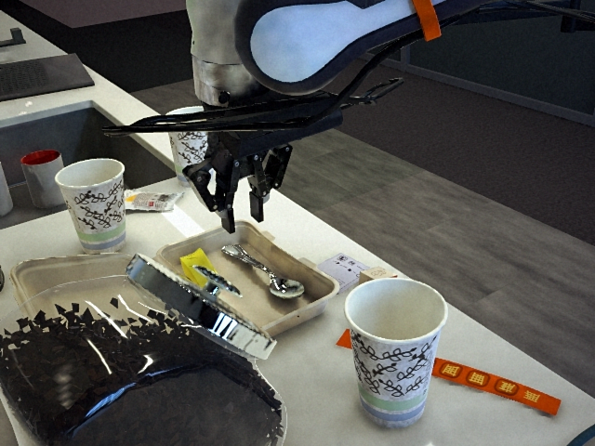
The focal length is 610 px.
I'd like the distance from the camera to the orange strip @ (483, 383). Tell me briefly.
Around 0.592 m.
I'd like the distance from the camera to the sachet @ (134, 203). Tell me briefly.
Around 0.949 m.
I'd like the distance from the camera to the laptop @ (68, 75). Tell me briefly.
Around 1.615 m.
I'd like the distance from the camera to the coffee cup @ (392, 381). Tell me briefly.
Around 0.517 m.
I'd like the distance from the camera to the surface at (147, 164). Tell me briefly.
Around 1.258 m.
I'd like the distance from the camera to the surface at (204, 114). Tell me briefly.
Around 0.619 m.
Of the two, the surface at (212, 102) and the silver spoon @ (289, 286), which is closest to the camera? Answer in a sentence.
The surface at (212, 102) sits closer.
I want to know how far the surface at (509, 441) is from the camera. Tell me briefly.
Roughly 0.534 m from the viewpoint.
